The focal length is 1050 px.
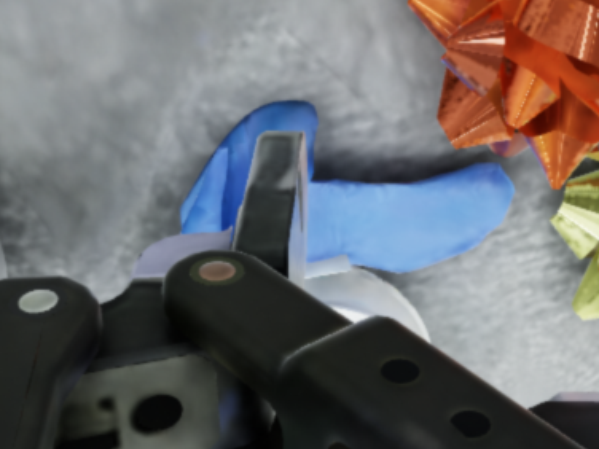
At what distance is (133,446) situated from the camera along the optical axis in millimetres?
117

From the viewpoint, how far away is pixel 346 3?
0.724 ft

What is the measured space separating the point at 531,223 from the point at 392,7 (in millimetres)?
71

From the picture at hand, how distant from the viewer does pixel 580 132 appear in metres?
0.23

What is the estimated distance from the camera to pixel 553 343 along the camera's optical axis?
0.28 meters

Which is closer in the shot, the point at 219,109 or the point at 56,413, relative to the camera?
the point at 56,413

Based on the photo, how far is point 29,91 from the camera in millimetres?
223

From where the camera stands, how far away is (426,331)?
27.3 cm

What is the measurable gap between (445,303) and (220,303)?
0.550 ft

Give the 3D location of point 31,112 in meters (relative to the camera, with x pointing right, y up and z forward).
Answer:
(-0.057, 0.024, 0.227)

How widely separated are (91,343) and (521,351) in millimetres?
193

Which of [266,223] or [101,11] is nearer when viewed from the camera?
[266,223]

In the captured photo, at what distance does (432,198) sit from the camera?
0.777 feet

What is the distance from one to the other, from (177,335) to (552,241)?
0.17 meters

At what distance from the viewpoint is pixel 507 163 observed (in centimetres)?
24.9

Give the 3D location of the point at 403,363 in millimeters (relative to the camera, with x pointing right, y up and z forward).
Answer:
(9, -13, 94)

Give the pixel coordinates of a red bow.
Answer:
[521,23]

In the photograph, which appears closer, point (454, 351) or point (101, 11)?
point (101, 11)
